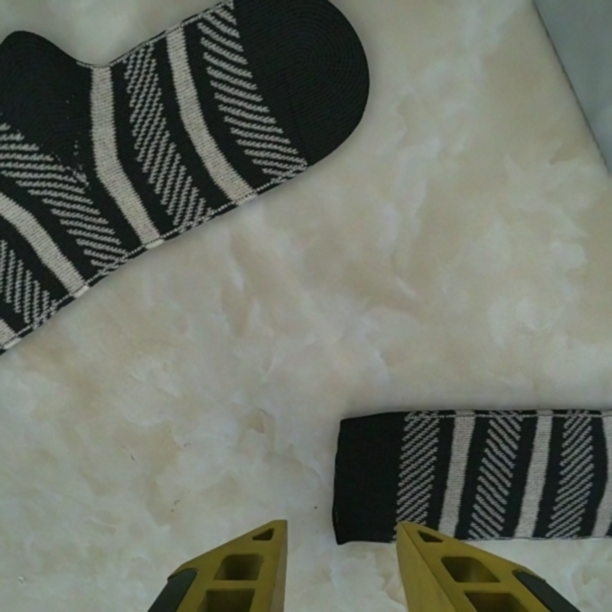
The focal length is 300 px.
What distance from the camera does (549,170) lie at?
5.75 inches

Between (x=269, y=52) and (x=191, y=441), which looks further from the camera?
(x=191, y=441)

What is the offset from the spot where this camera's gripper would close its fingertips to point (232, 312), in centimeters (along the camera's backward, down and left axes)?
(-5.1, -7.3, 4.9)

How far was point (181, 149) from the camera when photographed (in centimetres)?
13.5

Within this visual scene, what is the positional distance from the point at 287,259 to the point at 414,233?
2.56 inches

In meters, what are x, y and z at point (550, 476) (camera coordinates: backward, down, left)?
(-0.170, 0.097, -0.139)

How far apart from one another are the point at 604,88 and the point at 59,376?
0.290 meters

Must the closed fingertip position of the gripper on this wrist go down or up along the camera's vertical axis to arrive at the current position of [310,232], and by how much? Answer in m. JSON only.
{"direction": "up", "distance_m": 0.113}

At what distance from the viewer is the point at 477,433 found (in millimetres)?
164

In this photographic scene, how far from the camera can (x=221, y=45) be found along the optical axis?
0.426ft

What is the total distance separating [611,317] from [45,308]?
292 millimetres

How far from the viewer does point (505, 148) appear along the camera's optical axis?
0.472 ft

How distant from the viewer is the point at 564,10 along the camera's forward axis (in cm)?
12.5

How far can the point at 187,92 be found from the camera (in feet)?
0.435

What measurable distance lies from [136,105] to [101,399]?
14.6 cm

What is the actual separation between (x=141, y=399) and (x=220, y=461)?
55 mm

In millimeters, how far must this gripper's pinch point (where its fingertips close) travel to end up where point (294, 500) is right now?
81

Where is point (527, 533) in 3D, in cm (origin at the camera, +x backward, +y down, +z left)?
(-17.7, 13.4, -13.1)

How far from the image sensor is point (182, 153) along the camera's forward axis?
136 millimetres

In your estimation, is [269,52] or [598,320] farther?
[598,320]

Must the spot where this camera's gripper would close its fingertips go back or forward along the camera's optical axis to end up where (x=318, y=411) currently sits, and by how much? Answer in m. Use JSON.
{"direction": "forward", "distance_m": 0.062}

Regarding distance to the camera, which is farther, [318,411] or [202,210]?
[318,411]

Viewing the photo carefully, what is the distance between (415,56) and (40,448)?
0.901 ft

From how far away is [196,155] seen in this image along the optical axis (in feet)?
0.447

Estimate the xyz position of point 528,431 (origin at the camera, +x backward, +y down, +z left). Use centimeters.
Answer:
(-16.5, 6.9, -12.3)
